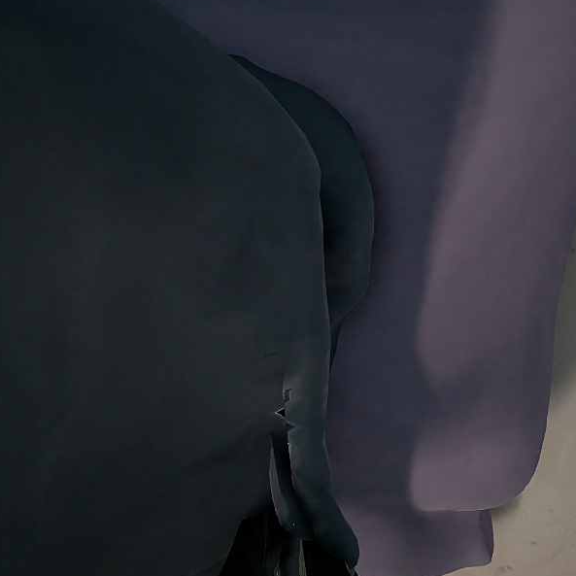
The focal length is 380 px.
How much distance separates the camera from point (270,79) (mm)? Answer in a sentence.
The distance between the lens and point (270,79) is 84 mm.
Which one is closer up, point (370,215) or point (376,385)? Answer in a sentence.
From the camera's viewpoint, the closer of point (370,215) and point (376,385) is point (370,215).
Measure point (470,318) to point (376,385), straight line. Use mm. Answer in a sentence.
The vector from point (470,318) to point (376,385) has a length of 31 mm.
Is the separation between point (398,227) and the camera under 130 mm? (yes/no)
yes
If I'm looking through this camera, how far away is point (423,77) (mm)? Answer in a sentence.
Point (423,77) appears at a camera distance of 77 mm.
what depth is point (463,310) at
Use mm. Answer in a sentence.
The z-distance from the camera to point (463,310) is 91 mm.
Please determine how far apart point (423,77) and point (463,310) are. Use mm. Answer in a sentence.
The actual distance between point (423,77) and point (463,310) is close to 52 mm.
